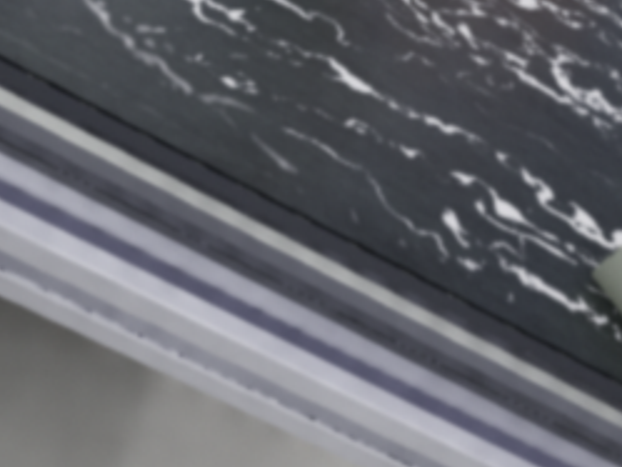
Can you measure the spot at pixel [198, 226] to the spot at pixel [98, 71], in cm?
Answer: 8.2 cm
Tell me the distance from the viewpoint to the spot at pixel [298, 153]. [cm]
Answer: 54.8 cm
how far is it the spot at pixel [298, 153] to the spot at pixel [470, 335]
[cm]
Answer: 11.9 cm
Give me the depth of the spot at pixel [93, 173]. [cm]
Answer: 51.5 cm
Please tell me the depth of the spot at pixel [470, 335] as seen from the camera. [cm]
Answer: 54.7 cm
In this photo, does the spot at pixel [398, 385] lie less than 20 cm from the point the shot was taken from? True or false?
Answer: false
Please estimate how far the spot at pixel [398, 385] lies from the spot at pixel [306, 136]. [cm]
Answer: 12.8 cm
